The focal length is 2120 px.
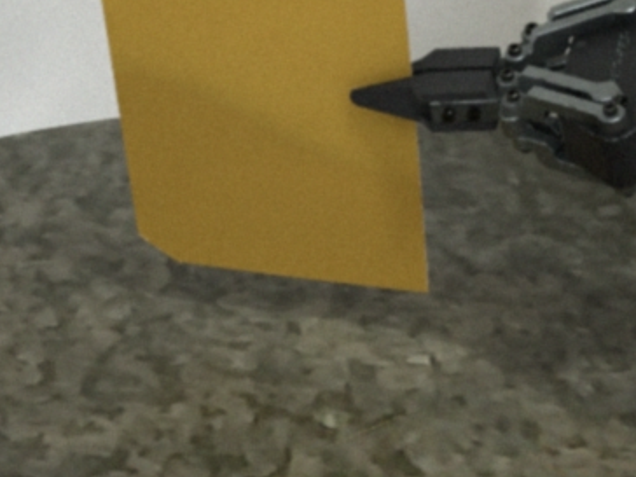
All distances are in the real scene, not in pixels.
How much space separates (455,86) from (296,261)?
0.457 ft

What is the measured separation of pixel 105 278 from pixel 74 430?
13.2 cm

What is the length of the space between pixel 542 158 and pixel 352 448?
0.142 metres

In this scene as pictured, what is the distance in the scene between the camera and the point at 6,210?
3.408ft

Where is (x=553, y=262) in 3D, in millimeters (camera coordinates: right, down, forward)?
(110, 11, 994)

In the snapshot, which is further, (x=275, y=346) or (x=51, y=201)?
(x=51, y=201)

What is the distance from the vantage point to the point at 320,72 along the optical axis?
2.746 ft

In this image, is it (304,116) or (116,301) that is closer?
(304,116)

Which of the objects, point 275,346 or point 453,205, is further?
point 453,205

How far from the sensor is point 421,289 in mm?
907

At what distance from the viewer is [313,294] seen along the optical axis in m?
0.964

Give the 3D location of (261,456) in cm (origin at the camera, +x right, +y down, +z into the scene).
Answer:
(-2.2, 8.6, 84.1)

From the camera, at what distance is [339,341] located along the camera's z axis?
3.035 feet

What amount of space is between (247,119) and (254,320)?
114 mm

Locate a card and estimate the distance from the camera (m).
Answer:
(205, 86), 0.858 m

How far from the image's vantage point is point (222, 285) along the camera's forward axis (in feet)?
3.184

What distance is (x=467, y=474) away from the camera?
83.1 cm

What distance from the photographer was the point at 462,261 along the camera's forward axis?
0.995m
